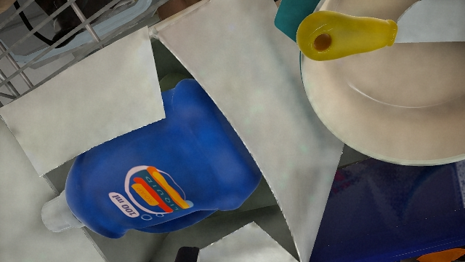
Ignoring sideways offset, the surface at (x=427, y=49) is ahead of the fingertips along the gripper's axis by 5.0 in.
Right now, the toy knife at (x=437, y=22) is 6.1 in from the gripper tips.
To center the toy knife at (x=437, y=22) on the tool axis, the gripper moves 3.1 in to the right and 3.9 in up.
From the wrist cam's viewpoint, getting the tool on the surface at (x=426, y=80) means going up.
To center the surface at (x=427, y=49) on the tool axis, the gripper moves 3.5 in to the right and 3.4 in up.
